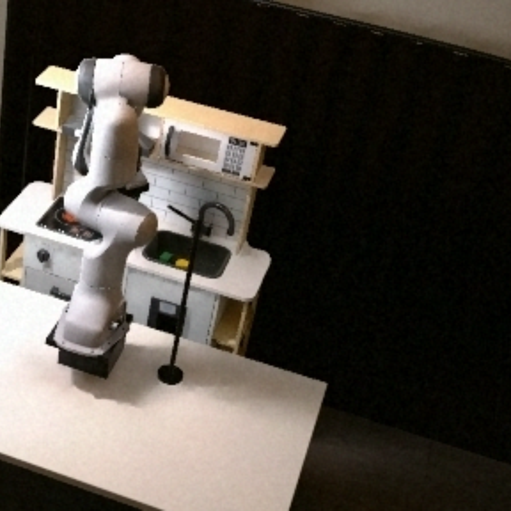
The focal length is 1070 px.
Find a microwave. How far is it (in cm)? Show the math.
Location: (240, 149)
Opposite edges: (161, 137), (253, 161)
Size in the image = √((253 - 161)² + (161 - 137)²) = 95 px
Physical size ≈ 26.9 cm
Depth = focal length × physical size / size in the image = 1070 × 26.9 / 95 = 303.0 cm
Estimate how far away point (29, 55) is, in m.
4.020
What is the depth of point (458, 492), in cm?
325.6
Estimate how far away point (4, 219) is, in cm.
320.0
